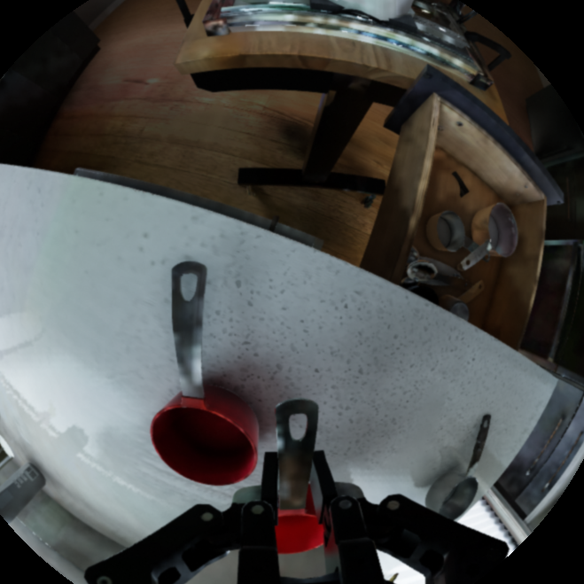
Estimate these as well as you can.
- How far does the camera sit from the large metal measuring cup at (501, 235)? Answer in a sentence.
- Its depth is about 30.4 cm.
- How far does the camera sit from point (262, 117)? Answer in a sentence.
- Its depth is about 96.6 cm.
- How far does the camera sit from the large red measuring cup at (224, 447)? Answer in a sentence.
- Its depth is about 15.7 cm.
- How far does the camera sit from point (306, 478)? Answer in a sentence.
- Its depth is about 9.9 cm.
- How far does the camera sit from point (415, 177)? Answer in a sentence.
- Its depth is about 22.0 cm.
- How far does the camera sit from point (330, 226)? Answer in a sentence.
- Its depth is about 104.2 cm.
